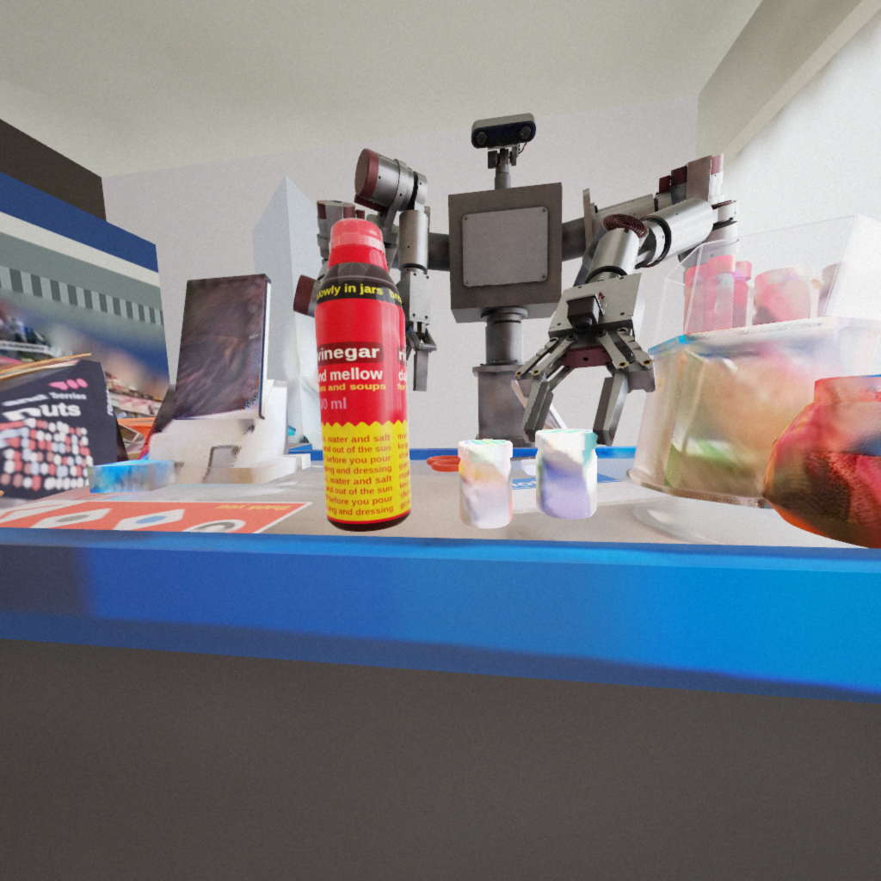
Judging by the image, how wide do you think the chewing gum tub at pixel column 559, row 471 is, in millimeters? 49 mm
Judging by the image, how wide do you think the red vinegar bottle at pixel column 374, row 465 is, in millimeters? 80 mm
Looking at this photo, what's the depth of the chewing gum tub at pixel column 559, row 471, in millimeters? 291 mm
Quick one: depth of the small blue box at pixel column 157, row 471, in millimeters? 515 mm
